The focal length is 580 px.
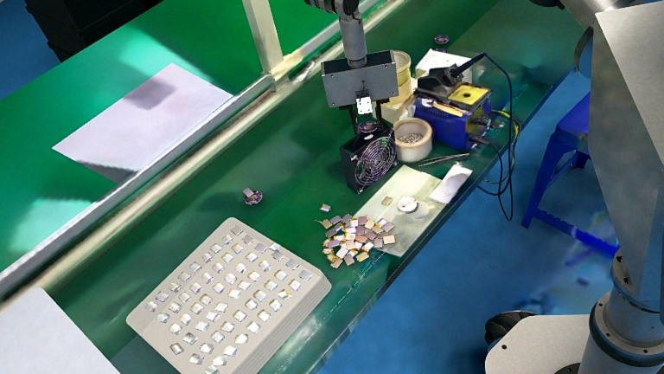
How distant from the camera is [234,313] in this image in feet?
3.573

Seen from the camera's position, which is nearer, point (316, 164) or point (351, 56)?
point (351, 56)

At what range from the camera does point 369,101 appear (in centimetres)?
114.1

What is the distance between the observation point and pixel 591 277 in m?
1.912

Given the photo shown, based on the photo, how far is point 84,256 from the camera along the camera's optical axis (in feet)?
4.392

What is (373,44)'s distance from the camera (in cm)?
175.3

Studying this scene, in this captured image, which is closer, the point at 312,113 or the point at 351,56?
the point at 351,56

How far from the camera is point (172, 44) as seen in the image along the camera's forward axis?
1.861m

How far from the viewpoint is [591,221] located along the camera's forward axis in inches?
81.41

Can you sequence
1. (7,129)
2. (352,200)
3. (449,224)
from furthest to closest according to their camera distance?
(449,224) > (7,129) > (352,200)

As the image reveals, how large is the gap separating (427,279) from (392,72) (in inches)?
42.49

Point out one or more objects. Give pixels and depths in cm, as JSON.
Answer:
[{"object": "yellow sponge", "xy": [467, 95], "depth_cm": 135.1}, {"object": "blue plastic stool", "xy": [562, 142], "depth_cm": 178.2}, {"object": "blue soldering station", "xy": [450, 125], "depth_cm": 134.6}, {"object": "white sheet", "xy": [162, 103], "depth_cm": 163.3}, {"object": "small whitish chips", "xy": [229, 351], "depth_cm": 103.5}, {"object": "pale work mat", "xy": [410, 181], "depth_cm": 133.0}]

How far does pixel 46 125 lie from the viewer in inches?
65.32

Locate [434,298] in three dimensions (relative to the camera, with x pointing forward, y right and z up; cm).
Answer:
(195.7, 34.8, -37.7)

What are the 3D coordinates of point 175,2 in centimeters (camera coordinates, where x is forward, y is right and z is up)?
(207.1, -56.3, 66.3)

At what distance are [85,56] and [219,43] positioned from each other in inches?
18.41

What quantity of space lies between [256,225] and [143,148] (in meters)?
0.413

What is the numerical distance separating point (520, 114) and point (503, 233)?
771 millimetres
